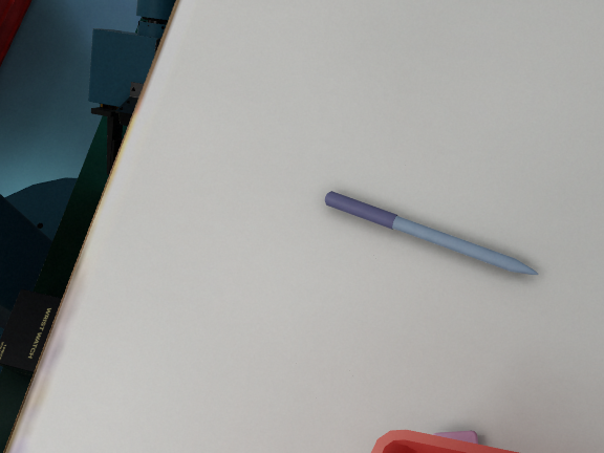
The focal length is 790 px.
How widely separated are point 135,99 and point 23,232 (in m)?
0.463

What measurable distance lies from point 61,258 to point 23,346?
6.17 inches

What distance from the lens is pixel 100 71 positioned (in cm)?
90.3

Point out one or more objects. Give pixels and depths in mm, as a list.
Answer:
- blue pen [510,261]: 494 mm

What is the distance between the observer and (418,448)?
1.303ft

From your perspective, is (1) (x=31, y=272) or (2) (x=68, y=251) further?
(1) (x=31, y=272)

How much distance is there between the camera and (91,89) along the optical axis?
911mm

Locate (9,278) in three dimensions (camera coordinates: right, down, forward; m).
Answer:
(-0.457, 0.081, 1.235)

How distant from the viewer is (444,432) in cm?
46.1

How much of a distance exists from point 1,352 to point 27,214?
74.1 cm

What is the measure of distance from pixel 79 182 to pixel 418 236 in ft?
2.283

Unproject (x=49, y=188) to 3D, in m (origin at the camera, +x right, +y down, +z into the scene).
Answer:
(-0.522, -0.079, 1.633)

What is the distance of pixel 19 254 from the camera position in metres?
1.249

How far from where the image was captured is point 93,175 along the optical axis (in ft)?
3.581

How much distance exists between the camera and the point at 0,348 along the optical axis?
3.044ft

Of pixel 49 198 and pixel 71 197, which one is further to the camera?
pixel 49 198

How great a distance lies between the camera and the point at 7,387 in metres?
0.985
